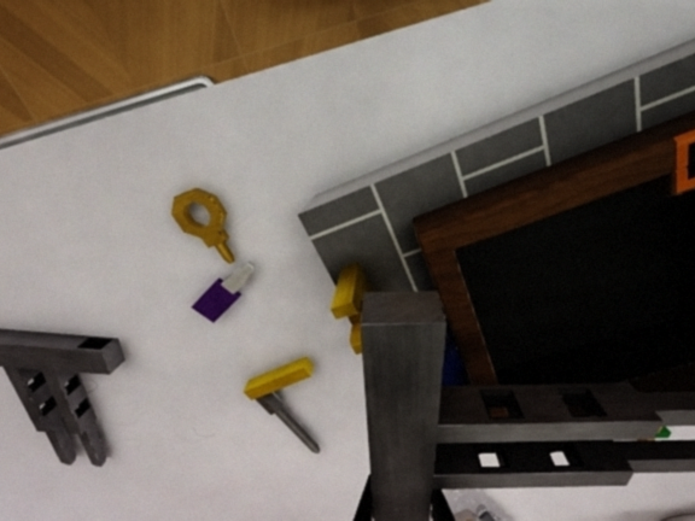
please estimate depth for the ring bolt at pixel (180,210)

0.183 metres

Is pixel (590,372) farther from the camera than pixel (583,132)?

yes

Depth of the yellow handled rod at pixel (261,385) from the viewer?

0.226 metres

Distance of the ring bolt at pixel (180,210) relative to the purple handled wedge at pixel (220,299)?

0.058 metres

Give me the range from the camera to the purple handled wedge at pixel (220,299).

0.207 metres

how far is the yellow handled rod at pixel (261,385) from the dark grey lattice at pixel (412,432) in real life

0.164 metres

